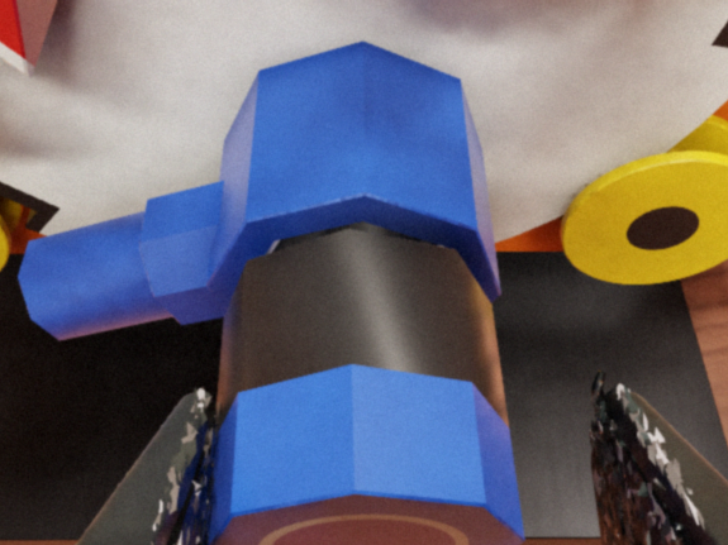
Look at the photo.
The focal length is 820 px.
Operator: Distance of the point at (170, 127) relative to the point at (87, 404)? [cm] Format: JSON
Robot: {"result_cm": 9.4}
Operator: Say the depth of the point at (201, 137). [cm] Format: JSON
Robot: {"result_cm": 12.8}
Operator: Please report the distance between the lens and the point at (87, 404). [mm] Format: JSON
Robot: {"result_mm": 194}
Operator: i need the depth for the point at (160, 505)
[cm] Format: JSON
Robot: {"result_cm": 7.7}
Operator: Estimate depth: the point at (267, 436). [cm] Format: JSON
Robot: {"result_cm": 8.6}
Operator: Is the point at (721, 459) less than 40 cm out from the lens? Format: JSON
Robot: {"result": true}
